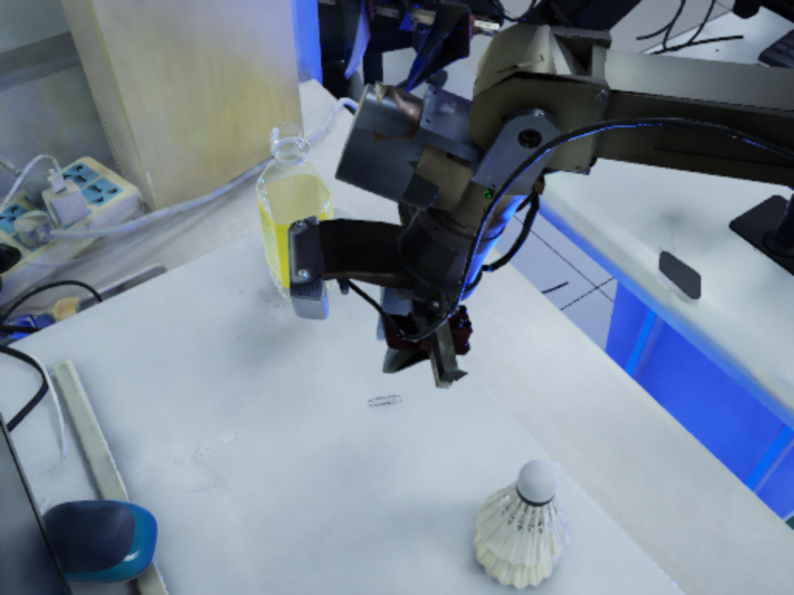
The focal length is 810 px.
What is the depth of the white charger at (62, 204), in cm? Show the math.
True size ≈ 3.6 cm
Edges: (49, 210), (83, 195)
Apparent size = √((83 - 49)² + (210 - 195)²) = 37 px
Depth = focal length × true size / apparent size = 810 × 3.6 / 37 = 78.8 cm
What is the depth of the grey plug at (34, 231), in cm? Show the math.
True size ≈ 3.6 cm
Edges: (34, 210), (34, 246)
Apparent size = 246 - 210 = 36 px
Depth = focal length × true size / apparent size = 810 × 3.6 / 36 = 81.0 cm
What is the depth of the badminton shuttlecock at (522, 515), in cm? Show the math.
True size ≈ 6.2 cm
Edges: (476, 526), (561, 506)
Apparent size = √((561 - 476)² + (526 - 506)²) = 87 px
Depth = focal length × true size / apparent size = 810 × 6.2 / 87 = 57.7 cm
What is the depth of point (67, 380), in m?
0.676
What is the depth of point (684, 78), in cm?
41.9
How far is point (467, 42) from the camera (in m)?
0.712
